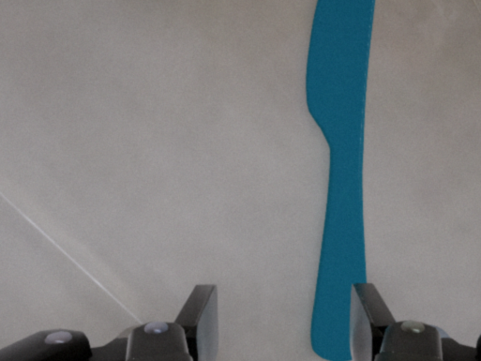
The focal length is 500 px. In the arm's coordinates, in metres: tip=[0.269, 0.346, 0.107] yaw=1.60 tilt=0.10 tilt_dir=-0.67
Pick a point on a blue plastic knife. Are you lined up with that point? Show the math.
Blue plastic knife: at (345, 31)
Spot straight below the gripper: (292, 261)
Gap right in the picture ≈ 0.020 m
Gap up in the picture ≈ 0.089 m
Picture right, in the arm's axes = (cos(yaw), sin(yaw)) = (cos(1.60), sin(1.60)) = (-0.029, 1.000)
Picture up, in the arm's axes = (-sin(yaw), cos(yaw)) = (-1.000, -0.029)
Move = gap right * picture right + gap up * picture up = 0.020 * (-0.029, 1.000) + 0.089 * (-1.000, -0.029) = (-0.090, 0.017) m
New position = tip + move = (0.269, 0.346) + (-0.090, 0.017) = (0.179, 0.363) m
Distance to move = sqrt((-0.090)^2 + 0.017^2) = 0.092 m
Lined up (within 0.02 m)? 0.092 >= 0.02, so no
